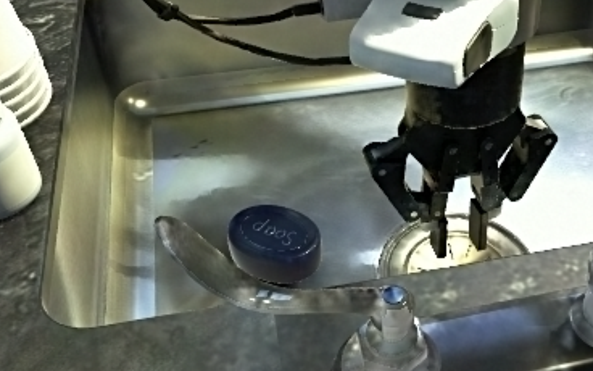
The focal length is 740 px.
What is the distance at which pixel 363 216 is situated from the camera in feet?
2.034

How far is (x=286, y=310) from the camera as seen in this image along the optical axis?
11.70 inches

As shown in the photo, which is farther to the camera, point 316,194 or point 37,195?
point 316,194

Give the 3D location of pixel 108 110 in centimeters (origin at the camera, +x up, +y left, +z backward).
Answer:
(6.8, 16.6, -69.4)

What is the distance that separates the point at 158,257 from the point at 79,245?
9.8cm

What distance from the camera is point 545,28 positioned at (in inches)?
29.57

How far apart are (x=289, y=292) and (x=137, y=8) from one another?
0.458 metres

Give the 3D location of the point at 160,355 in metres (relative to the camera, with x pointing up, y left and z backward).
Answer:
(-0.080, 0.063, -0.361)

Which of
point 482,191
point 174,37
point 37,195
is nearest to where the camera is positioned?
point 37,195

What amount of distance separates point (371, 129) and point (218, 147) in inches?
5.60

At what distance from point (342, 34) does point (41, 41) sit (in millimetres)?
285

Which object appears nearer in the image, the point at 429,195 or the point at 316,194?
the point at 429,195

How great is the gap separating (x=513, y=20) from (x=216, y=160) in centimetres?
35.1

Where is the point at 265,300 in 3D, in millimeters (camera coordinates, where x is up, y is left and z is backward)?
(-45, 12, -297)

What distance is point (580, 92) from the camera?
712 mm

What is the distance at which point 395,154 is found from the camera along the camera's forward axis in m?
0.477

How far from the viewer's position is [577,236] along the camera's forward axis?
58.4 centimetres

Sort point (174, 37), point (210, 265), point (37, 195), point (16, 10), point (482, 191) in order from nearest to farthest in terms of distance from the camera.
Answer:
point (210, 265) → point (37, 195) → point (482, 191) → point (16, 10) → point (174, 37)

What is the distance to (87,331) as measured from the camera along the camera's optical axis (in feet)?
1.230

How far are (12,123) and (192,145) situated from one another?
284 millimetres

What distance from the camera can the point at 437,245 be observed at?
530mm

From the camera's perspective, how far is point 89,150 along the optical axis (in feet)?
1.929
